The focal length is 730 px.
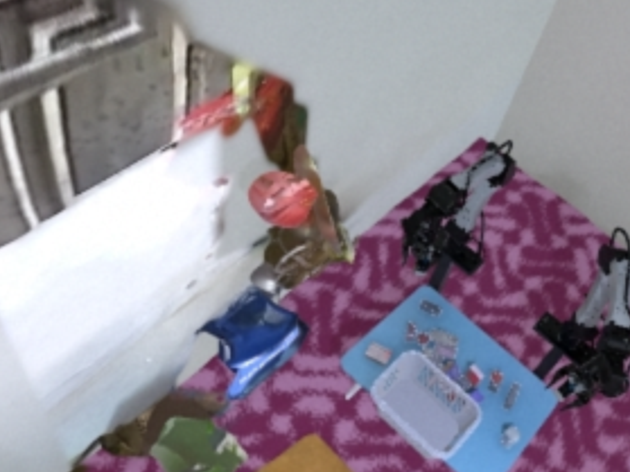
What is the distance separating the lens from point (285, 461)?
2.242 m

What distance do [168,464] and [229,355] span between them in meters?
0.356

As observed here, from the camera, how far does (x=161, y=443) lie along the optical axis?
198.0cm

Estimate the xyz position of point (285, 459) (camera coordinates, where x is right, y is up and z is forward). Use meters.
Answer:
(-0.084, -0.673, 2.245)

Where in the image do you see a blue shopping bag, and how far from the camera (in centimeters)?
(245, 351), 225.5 centimeters

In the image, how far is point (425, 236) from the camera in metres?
1.926

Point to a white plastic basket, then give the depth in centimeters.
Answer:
(403, 409), 211.9 centimeters

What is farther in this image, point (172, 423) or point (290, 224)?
point (172, 423)

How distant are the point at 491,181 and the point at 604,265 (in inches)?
15.53

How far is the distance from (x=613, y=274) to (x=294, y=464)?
1.097 metres

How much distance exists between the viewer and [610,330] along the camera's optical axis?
5.780 feet

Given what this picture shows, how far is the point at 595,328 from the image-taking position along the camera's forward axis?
2.020m

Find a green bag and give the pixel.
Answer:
(181,459)

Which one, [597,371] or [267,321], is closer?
[597,371]

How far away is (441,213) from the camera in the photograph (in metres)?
1.897

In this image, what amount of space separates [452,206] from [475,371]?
561 millimetres

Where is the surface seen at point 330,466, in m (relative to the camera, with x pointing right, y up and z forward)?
(0.051, -0.699, 2.245)

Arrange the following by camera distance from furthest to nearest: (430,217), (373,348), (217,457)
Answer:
1. (373,348)
2. (217,457)
3. (430,217)

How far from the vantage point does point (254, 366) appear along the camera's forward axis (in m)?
2.313

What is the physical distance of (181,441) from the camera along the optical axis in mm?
1996
